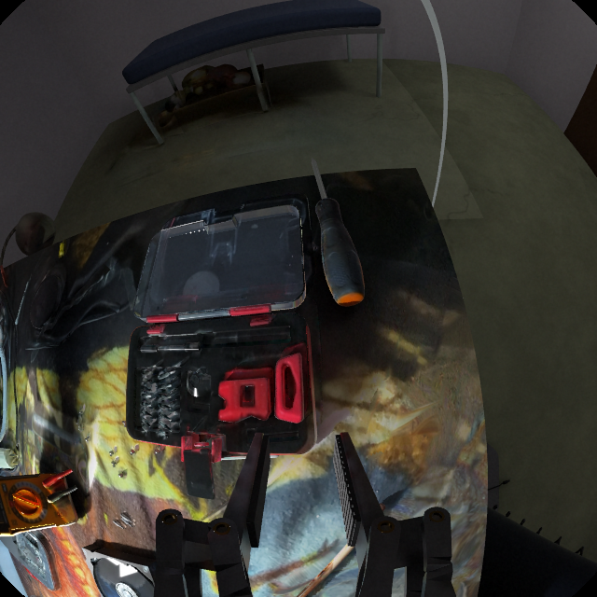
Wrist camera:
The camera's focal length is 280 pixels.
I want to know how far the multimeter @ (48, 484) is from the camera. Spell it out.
One hundred fifty-seven millimetres
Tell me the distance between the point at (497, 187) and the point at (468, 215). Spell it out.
Three hundred twenty-five millimetres
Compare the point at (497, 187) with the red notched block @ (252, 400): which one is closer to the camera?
The red notched block @ (252, 400)
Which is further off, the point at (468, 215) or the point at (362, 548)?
The point at (468, 215)
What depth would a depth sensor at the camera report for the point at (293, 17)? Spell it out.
Nine hundred fifty-one millimetres
